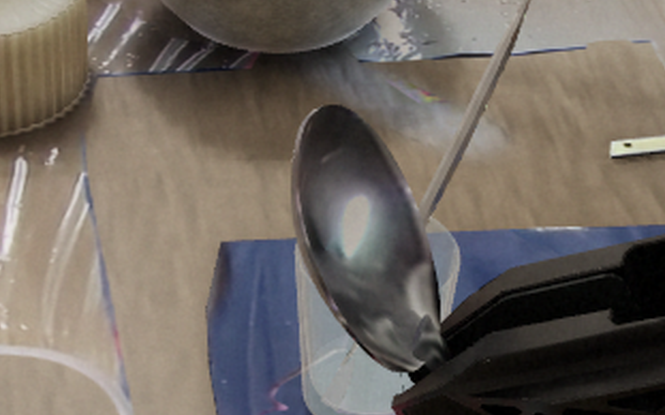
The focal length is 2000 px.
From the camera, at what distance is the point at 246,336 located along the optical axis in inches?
26.85

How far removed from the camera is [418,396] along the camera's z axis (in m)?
0.386

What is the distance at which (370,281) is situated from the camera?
390 mm

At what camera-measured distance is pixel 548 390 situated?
0.365m

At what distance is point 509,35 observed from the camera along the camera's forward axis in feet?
2.027

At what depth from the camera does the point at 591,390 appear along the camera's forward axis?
0.359 metres

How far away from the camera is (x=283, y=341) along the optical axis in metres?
0.681

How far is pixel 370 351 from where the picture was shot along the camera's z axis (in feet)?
1.214

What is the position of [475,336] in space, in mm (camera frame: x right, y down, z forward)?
(28, 25, 392)

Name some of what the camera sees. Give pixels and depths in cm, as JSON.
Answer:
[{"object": "silver spoon", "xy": [370, 210], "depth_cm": 39.1}]
